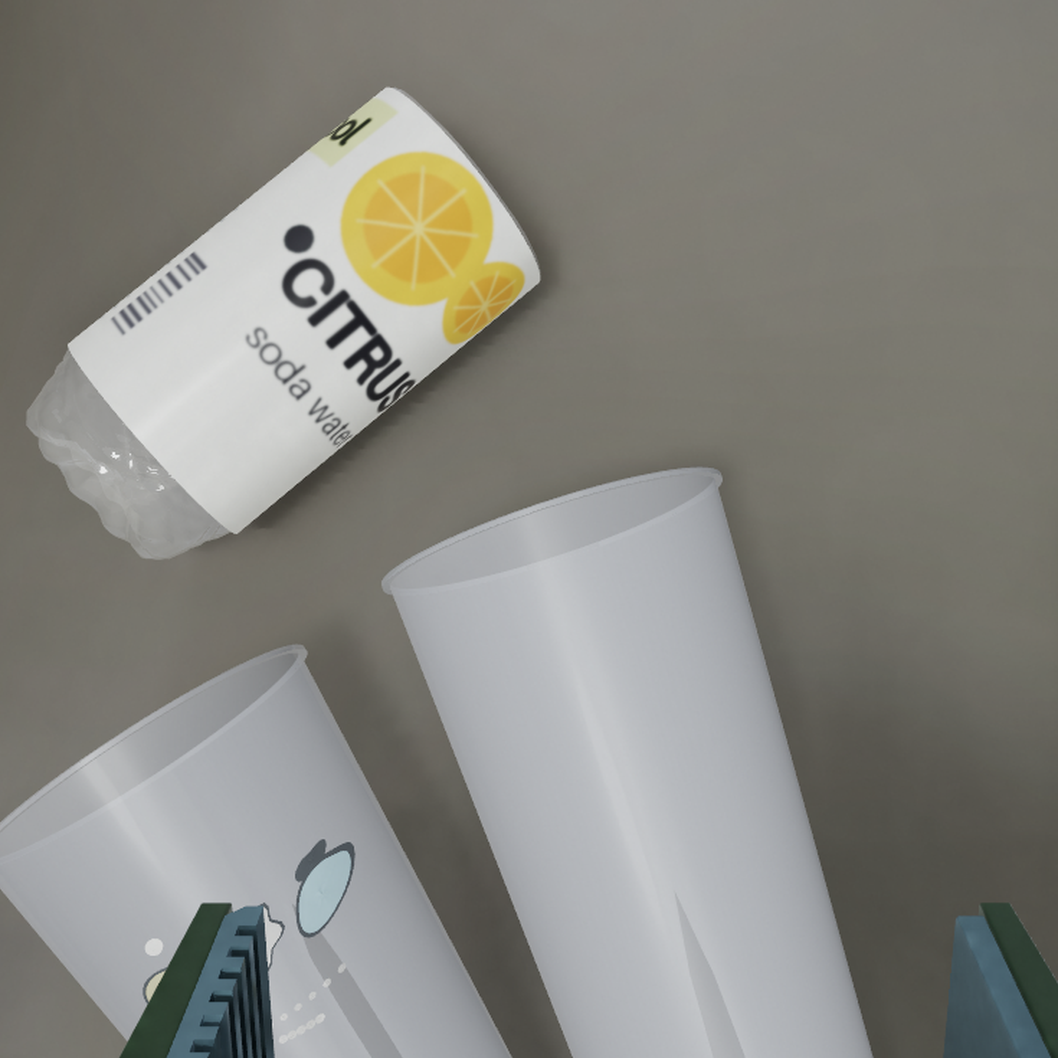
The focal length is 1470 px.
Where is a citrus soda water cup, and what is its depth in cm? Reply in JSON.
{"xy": [157, 452], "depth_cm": 32.9}
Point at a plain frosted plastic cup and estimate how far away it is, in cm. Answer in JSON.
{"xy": [644, 793], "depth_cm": 29.1}
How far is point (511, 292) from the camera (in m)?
0.358
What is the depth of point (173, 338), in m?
0.331
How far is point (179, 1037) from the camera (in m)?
0.146
